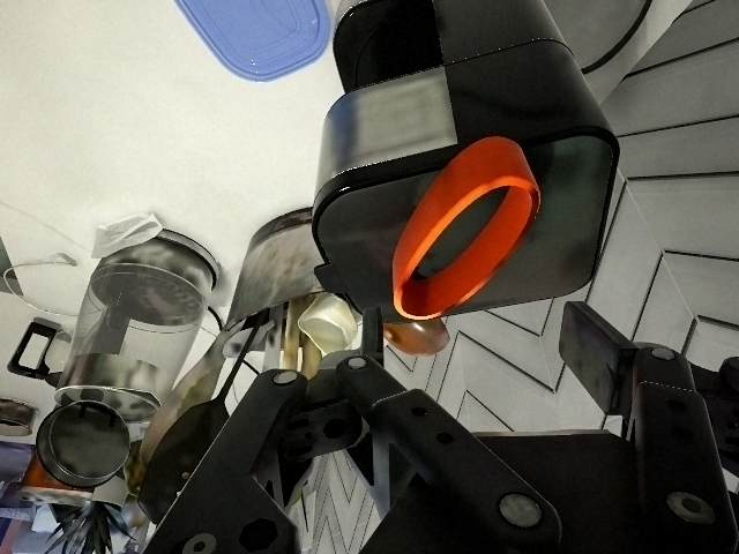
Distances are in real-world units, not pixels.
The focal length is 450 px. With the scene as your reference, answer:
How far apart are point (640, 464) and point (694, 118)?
0.387 meters

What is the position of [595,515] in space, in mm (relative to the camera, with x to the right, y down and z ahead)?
(37, 39, 73)

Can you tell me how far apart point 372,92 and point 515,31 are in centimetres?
9.1

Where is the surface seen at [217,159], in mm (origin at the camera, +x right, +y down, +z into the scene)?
(-179, -138, 526)

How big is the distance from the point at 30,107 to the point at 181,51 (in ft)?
0.627

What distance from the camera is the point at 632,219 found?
1.286ft

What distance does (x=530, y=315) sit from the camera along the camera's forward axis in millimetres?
491

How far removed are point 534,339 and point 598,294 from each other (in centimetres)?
9.2

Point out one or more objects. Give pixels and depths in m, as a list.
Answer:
- small crumpled packet (117, 239): 0.611 m
- orange ring (461, 174): 0.201 m
- glass kettle (113, 349): 0.522 m
- cream utensil (323, 331): 0.518 m

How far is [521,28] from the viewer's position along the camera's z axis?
263 millimetres

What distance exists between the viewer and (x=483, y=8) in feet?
0.949

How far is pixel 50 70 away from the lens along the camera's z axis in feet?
1.450

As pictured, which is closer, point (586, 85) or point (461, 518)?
point (461, 518)

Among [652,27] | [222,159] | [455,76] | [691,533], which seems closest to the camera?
[691,533]

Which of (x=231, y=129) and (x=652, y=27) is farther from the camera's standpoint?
(x=231, y=129)

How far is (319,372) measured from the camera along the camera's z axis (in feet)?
0.405

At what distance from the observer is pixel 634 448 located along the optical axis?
8.8 centimetres

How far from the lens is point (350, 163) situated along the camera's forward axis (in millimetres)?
232
